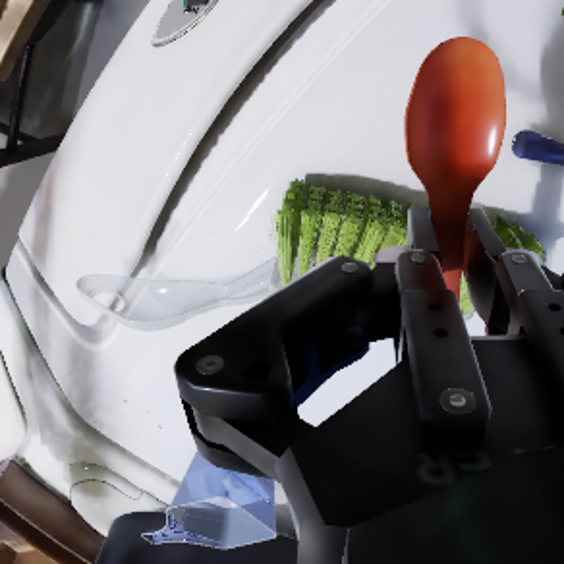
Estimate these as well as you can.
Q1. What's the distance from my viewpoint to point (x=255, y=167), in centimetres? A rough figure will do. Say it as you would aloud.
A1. Twenty-seven centimetres.

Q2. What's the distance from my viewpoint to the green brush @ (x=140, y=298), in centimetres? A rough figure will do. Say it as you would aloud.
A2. Thirty-two centimetres.

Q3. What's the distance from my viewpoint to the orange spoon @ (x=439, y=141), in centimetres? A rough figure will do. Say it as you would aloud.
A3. Fifteen centimetres.

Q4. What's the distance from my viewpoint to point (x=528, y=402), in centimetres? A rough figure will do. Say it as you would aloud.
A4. Eight centimetres.

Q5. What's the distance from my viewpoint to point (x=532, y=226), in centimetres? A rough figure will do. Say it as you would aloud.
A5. Twenty-five centimetres.

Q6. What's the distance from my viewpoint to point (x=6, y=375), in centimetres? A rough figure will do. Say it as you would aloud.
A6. Forty-six centimetres.

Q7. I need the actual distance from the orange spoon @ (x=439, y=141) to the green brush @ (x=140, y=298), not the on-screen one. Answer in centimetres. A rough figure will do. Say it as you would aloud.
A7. Twenty-four centimetres.

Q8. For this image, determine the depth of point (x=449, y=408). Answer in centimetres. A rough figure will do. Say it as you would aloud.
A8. Seven centimetres.

